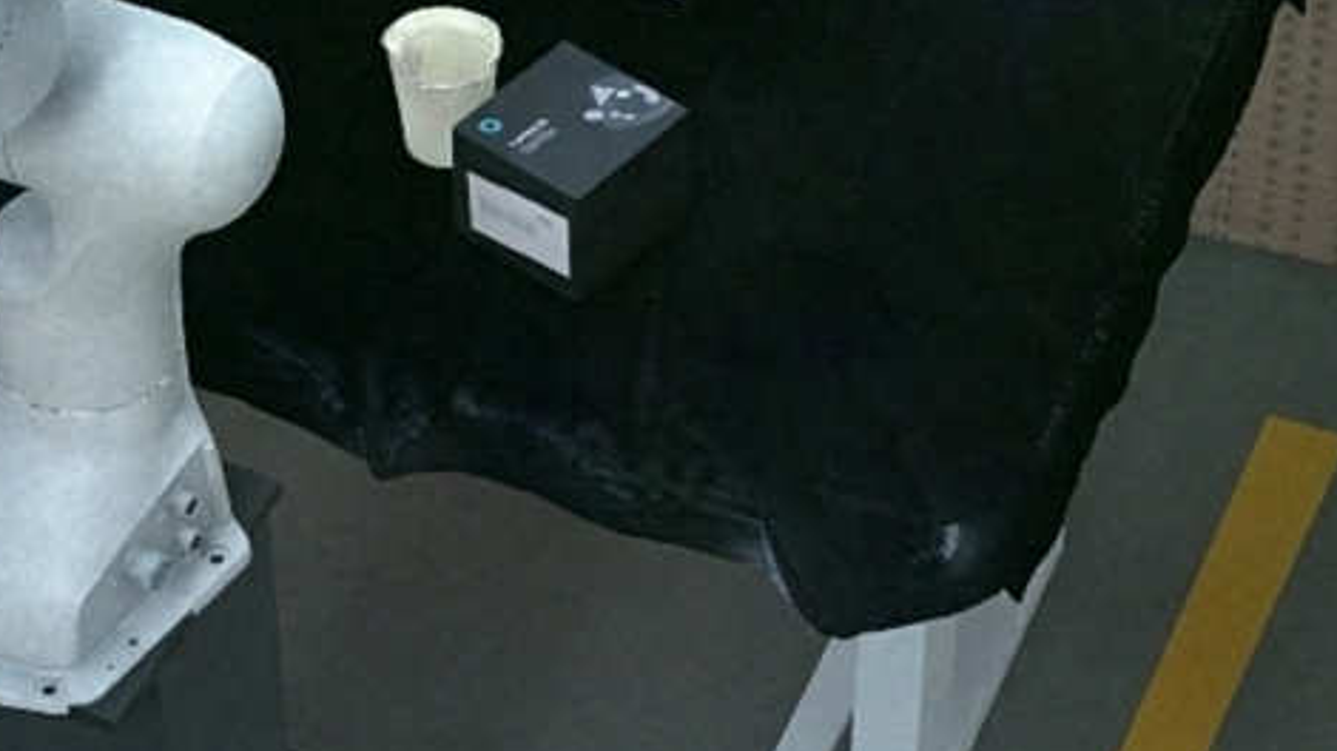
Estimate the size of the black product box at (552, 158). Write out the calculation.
Physical span: about 14.5 cm
Edges: (472, 111), (668, 227)
Span in the image = sqrt((668 - 472)^2 + (227 - 111)^2) = 228 px
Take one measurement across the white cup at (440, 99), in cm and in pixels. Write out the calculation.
Physical span: about 10.0 cm
Edges: (440, 9), (440, 167)
Span in the image = 167 - 9 = 158 px
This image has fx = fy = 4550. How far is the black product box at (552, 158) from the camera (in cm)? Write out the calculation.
Distance = focal length * physical span / span in the image = 4550 * 14.5 / 228 = 289.4 cm
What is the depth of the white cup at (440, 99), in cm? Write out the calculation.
Distance = focal length * physical span / span in the image = 4550 * 10.0 / 158 = 288.0 cm
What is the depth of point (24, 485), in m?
2.548
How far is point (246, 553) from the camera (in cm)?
262.5
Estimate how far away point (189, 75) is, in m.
2.363
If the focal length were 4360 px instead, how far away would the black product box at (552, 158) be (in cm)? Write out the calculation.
Distance = focal length * physical span / span in the image = 4360 * 14.5 / 228 = 277.3 cm
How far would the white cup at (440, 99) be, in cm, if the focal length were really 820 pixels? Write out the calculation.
Distance = focal length * physical span / span in the image = 820 * 10.0 / 158 = 51.9 cm
